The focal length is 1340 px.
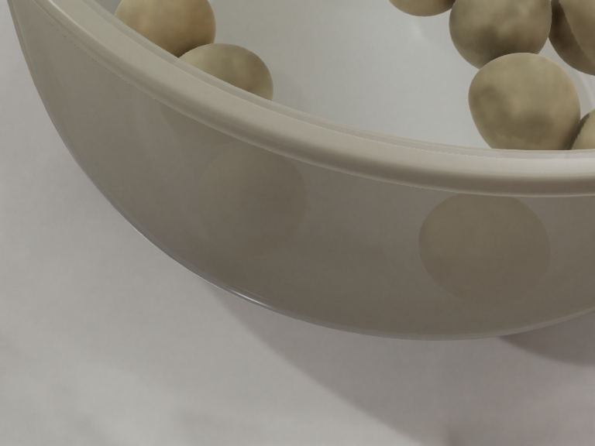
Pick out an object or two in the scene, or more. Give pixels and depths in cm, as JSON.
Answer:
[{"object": "raw dough ball", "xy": [510, 92], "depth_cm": 37.1}]

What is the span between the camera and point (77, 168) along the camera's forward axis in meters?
0.375

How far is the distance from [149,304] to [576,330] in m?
0.115

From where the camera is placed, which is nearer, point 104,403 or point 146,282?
point 104,403

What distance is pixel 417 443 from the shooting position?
13.19 inches

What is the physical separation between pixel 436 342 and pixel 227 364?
0.184ft

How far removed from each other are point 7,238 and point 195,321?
5.6 centimetres

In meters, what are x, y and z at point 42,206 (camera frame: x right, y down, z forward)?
(-0.070, -0.005, 0.365)

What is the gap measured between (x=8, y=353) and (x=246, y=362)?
60 millimetres

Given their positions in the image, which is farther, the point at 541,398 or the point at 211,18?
the point at 211,18

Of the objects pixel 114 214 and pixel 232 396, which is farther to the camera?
pixel 114 214

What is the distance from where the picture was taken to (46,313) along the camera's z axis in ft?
1.131

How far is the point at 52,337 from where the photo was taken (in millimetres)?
341

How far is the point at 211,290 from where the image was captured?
0.355m

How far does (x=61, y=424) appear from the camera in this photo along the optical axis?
326 mm

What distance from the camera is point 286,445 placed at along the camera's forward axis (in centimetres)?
33.0

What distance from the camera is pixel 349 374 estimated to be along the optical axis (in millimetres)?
345

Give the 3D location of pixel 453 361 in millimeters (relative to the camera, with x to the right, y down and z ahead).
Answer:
(41, 36, 351)
